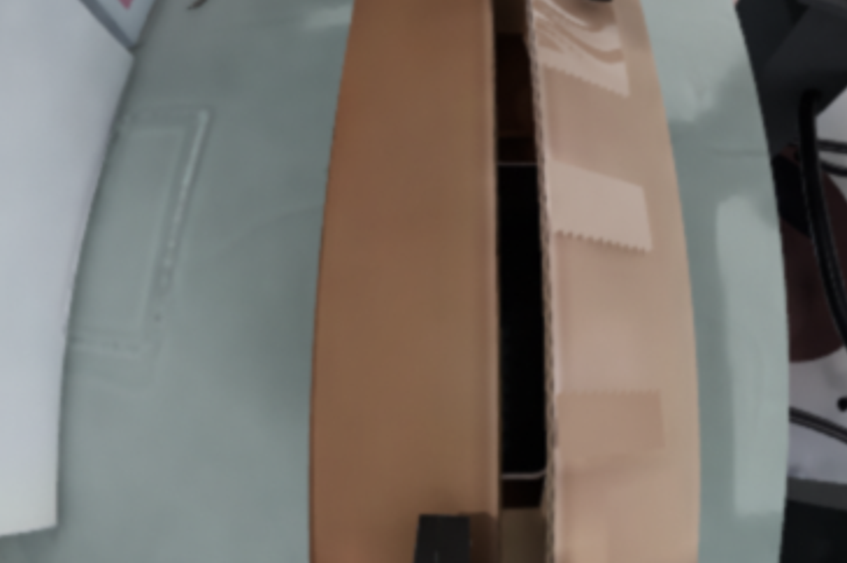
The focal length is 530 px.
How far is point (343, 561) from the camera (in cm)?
12.1
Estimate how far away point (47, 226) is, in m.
0.253
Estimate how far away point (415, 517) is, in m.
0.118
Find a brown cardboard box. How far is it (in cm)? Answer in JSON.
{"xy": [578, 94], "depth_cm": 13.8}
